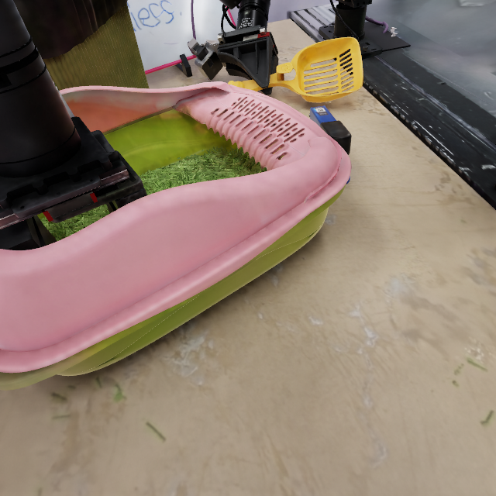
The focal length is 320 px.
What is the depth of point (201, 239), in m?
0.228
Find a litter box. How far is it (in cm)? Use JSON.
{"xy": [258, 266], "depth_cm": 29.8}
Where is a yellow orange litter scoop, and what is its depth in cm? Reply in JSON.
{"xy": [328, 51], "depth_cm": 54.9}
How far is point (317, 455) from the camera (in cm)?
22.7
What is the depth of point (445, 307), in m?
0.289
